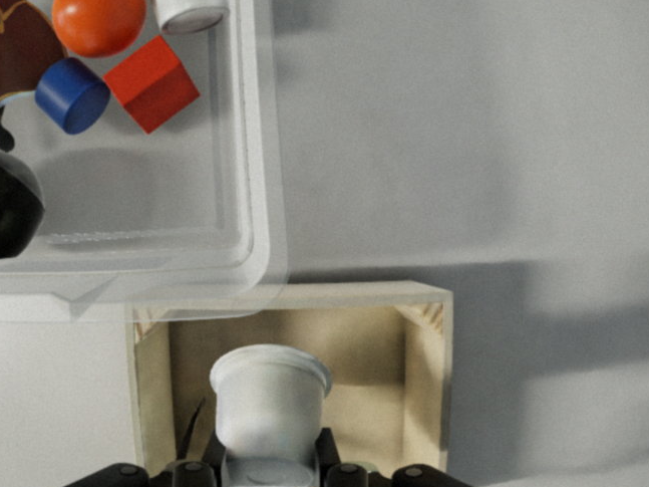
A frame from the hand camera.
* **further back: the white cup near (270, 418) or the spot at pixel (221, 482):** the white cup near (270, 418)
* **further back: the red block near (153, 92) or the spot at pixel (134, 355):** the red block near (153, 92)
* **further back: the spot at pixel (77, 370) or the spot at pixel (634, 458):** the spot at pixel (634, 458)
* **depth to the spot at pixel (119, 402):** 23.3 cm
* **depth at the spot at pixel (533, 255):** 25.7 cm
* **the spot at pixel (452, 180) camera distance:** 25.3 cm
